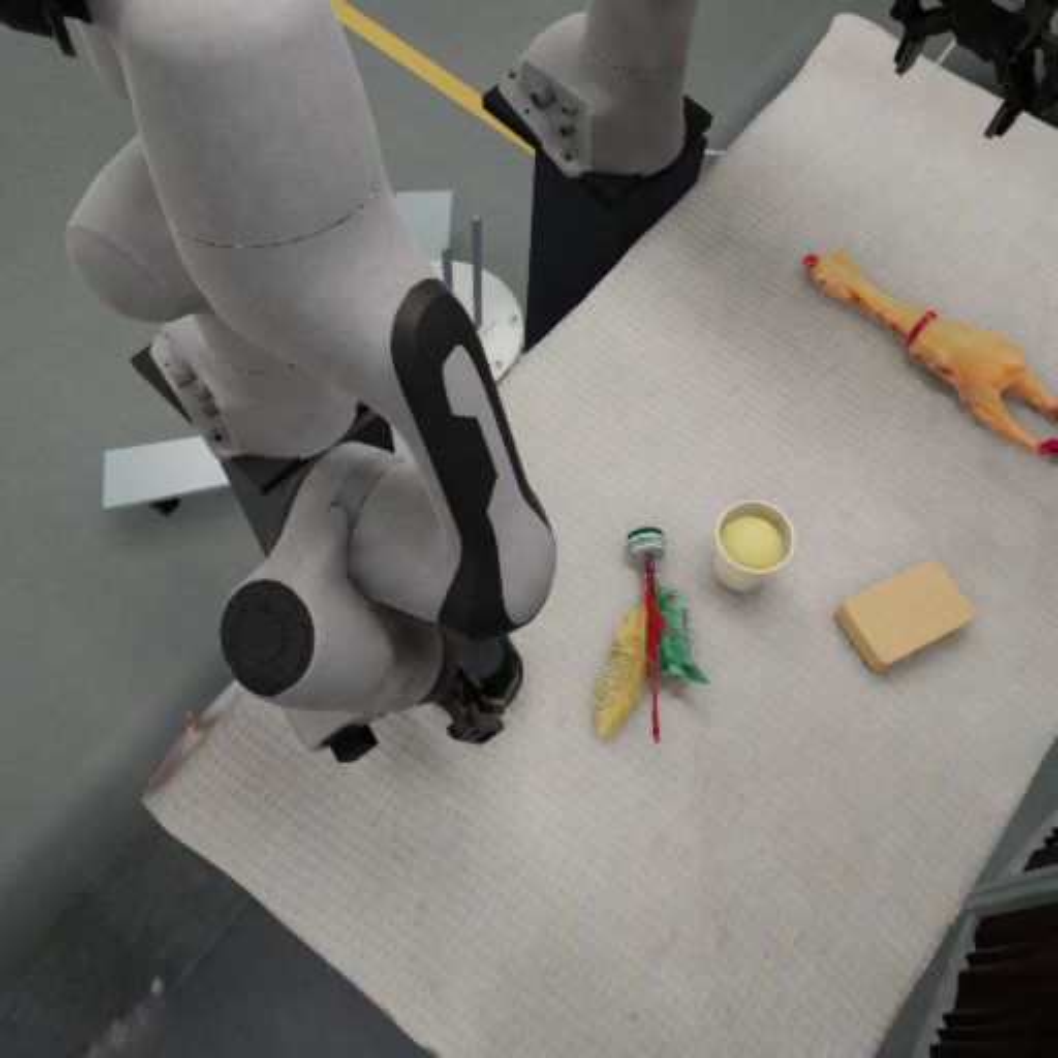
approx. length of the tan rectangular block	11.2 centimeters.
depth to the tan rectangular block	106.0 centimeters.
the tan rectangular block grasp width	7.0 centimeters.
